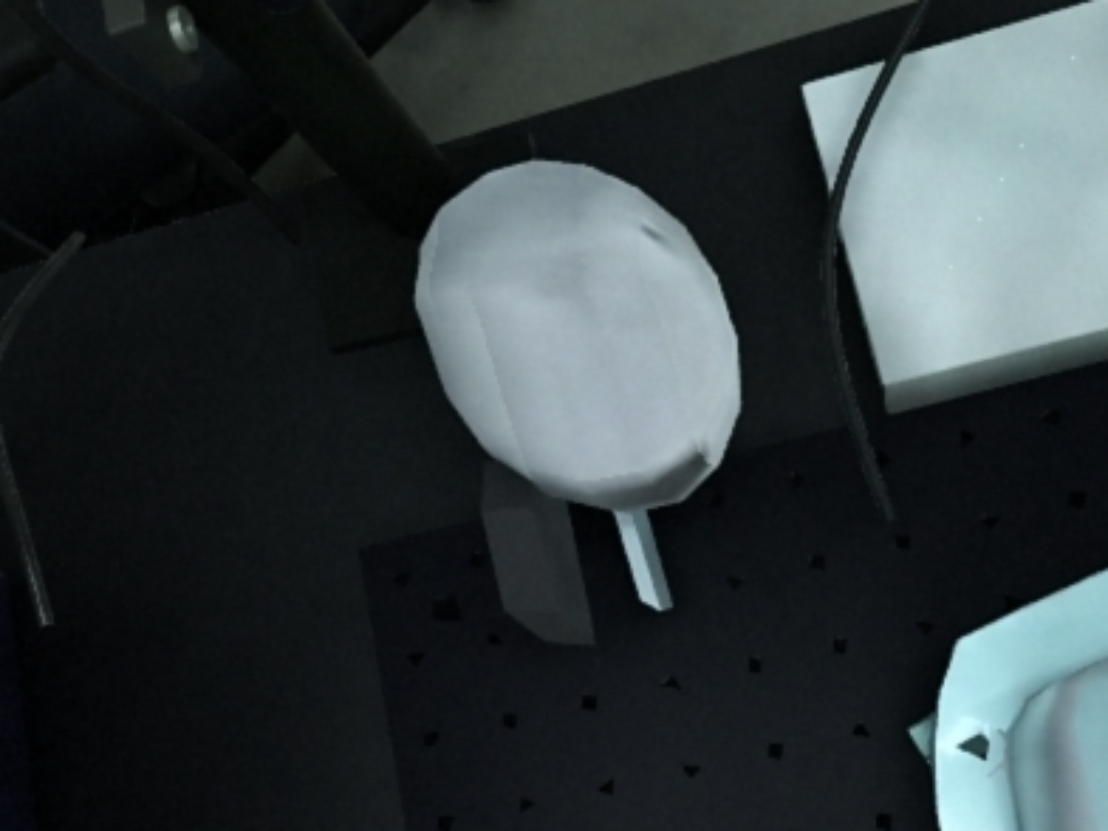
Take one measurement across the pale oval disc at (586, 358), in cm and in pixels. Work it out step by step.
Real size ≈ 13.1 cm
Edge pixels: (529, 161), (660, 609)
Size in the image = √((660 - 529)² + (609 - 161)²) = 467 px
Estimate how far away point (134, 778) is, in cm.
53.7
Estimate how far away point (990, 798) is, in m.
0.421
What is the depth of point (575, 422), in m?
0.396
